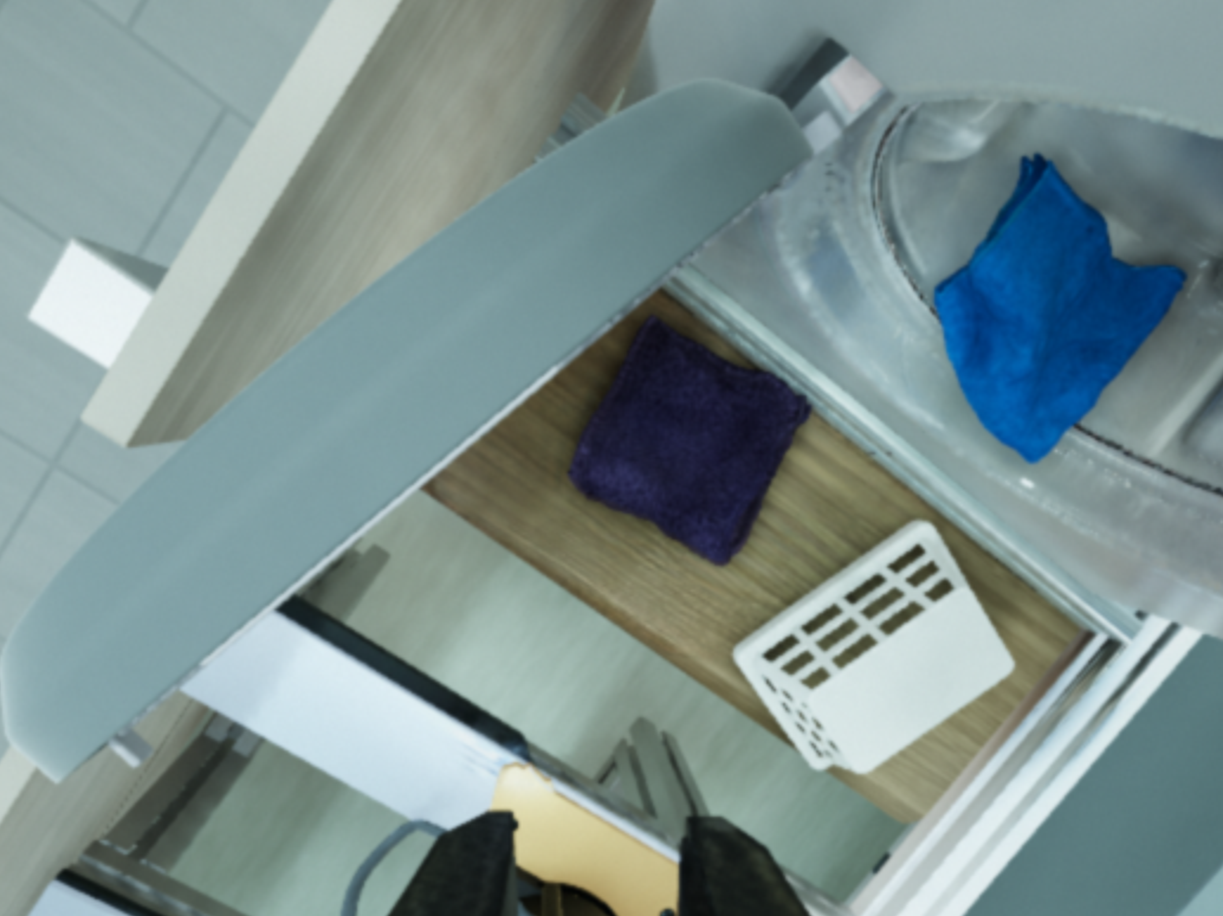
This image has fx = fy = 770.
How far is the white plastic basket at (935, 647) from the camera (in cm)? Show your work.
True size ≈ 14.0 cm
Edges: (780, 723), (971, 589)
Apparent size = √((971 − 780)² + (723 − 589)²) = 233 px
Depth = focal length × true size ÷ apparent size = 770 × 14.0 ÷ 233 = 46.3 cm
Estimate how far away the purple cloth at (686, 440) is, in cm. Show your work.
True size ≈ 10.8 cm
Edges: (603, 398), (770, 482)
Apparent size = √((770 − 603)² + (482 − 398)²) = 187 px
Depth = focal length × true size ÷ apparent size = 770 × 10.8 ÷ 187 = 44.5 cm
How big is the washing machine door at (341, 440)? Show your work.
True size ≈ 17.1 cm
Edges: (9, 740), (738, 85)
Apparent size = √((738 − 9)² + (740 − 85)²) = 980 px
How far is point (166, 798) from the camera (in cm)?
47.3
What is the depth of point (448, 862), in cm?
9.4
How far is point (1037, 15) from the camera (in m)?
0.131
